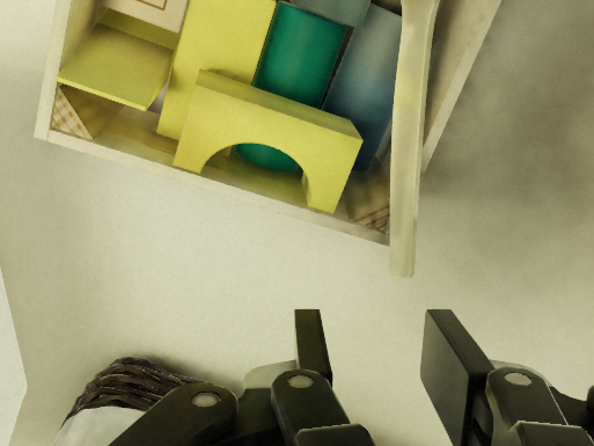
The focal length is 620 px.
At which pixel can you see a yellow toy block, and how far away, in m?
(214, 43), 0.229 m

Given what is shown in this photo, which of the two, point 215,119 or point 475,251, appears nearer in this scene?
point 215,119

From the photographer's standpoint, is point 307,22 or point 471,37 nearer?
point 471,37

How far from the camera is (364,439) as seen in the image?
9.4cm

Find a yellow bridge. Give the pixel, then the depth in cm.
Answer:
(293, 133), 21.4 cm

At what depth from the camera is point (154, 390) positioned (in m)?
0.30

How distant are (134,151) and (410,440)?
0.772 feet

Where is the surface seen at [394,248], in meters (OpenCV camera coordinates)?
(0.034, 0.009, 0.217)

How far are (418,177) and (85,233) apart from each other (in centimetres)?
16.3

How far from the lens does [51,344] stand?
1.032 ft

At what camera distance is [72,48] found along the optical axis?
0.690 feet

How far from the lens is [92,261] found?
29.7 centimetres

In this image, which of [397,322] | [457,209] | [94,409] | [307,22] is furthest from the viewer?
[397,322]

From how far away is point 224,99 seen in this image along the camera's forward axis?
20.7cm

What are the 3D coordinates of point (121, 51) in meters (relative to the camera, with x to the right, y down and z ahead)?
(-0.062, -0.061, 0.223)

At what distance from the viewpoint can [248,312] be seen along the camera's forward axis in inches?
12.28

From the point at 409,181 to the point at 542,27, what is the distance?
106mm

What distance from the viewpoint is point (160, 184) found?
0.931 ft

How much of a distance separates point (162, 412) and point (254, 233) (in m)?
0.19
